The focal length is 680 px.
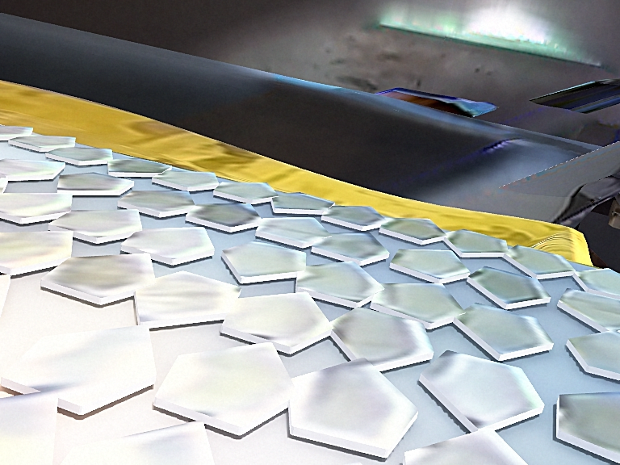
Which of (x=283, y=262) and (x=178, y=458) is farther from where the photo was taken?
(x=283, y=262)

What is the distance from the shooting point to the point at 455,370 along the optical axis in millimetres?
259

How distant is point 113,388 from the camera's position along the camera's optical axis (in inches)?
8.20

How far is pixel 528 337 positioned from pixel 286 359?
117 mm

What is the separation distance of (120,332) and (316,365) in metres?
0.072

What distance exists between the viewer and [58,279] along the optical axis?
279 millimetres

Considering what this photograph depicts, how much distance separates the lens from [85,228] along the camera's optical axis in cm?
34.3

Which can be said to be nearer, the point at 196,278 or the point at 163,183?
the point at 196,278

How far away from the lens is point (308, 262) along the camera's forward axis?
365mm

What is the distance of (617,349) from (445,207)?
0.284m

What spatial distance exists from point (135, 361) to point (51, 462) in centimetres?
5.7

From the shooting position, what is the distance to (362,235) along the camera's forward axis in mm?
415

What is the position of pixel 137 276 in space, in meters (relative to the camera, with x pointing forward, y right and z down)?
(0.295, -0.075, 0.019)

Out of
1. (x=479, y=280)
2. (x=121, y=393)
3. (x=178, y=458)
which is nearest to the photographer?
(x=178, y=458)

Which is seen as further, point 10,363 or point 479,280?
point 479,280

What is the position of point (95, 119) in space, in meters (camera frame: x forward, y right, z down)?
(0.650, -0.205, -0.108)

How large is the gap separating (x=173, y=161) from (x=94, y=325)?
349 mm

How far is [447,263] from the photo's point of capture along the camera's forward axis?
0.390 metres

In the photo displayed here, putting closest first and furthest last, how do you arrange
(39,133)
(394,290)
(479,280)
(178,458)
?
(178,458) → (394,290) → (479,280) → (39,133)

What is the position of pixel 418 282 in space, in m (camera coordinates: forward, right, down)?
(0.364, 0.058, 0.027)

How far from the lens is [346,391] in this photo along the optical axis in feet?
0.754

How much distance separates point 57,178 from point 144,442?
0.969 ft

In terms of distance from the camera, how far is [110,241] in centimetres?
34.4
